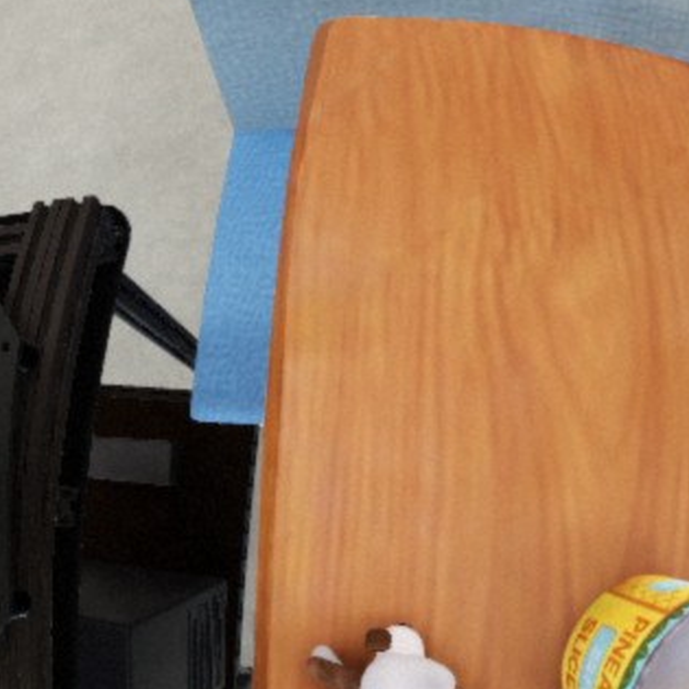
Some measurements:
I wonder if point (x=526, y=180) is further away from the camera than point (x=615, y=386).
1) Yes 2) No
1
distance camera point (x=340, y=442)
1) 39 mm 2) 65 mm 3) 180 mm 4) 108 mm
3
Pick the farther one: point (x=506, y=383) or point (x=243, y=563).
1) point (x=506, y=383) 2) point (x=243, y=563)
2
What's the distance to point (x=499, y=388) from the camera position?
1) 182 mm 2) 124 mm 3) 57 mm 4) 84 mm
1
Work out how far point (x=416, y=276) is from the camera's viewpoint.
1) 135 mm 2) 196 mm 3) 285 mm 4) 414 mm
2
